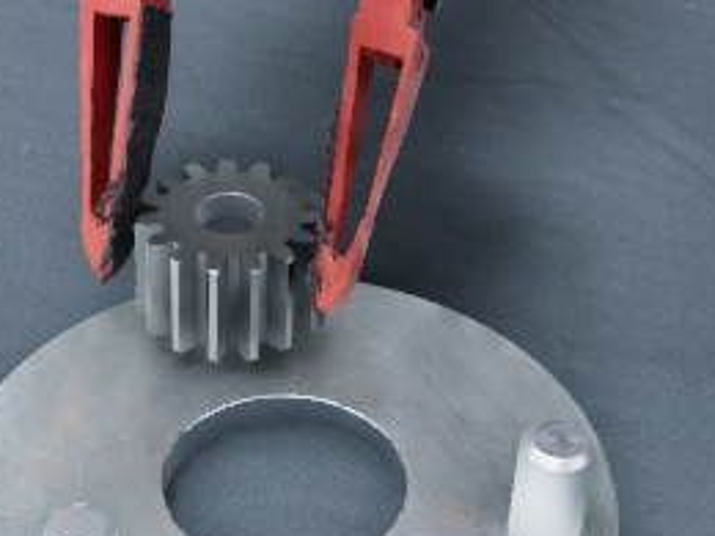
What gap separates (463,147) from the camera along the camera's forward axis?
1.491 feet

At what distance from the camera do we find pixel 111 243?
0.36 metres

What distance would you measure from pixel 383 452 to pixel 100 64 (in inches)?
4.14

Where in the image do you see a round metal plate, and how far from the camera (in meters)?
(86, 430), 0.346 meters

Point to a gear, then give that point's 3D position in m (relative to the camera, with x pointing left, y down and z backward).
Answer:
[182,281], at (0.037, 0.003, -0.348)

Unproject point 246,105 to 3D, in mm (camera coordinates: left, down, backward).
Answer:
(32, -47, -467)

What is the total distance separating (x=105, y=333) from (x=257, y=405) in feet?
0.13

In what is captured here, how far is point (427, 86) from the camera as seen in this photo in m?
0.48

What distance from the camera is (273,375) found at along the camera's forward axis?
1.191 feet

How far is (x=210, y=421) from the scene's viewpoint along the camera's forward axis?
1.160 feet

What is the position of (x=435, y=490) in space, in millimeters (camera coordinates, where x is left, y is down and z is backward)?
(-16, 46, -337)

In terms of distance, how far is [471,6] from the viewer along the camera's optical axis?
52.0 cm

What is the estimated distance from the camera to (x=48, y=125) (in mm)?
454

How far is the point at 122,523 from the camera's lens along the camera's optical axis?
326mm
